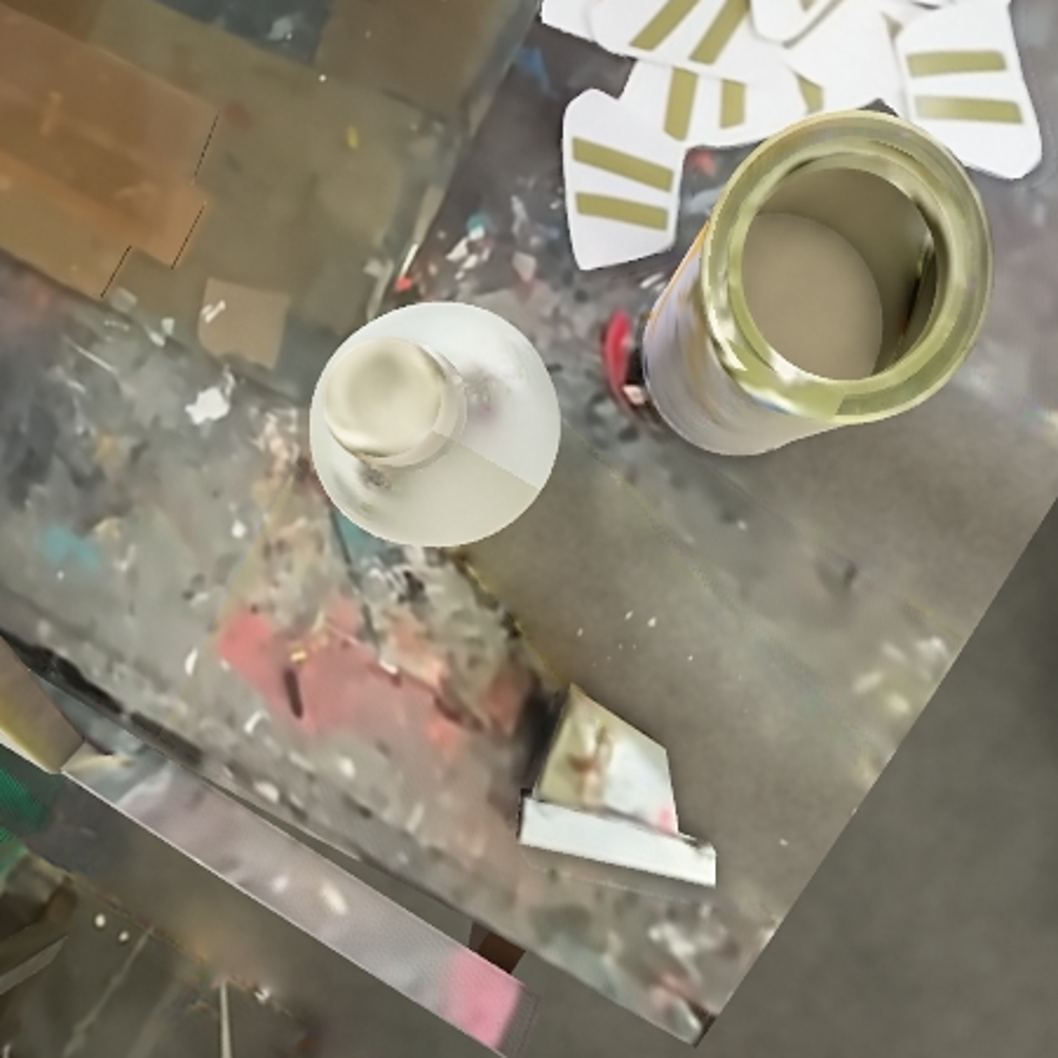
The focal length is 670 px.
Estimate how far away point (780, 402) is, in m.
0.250
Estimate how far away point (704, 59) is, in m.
0.387
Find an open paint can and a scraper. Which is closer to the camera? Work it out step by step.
Open paint can: pixel (822, 245), depth: about 32.5 cm
Scraper: pixel (613, 810), depth: about 37.8 cm
Compare the depths: 32.5 < 37.8
Closer to the camera: open paint can
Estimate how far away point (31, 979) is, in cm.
126.6
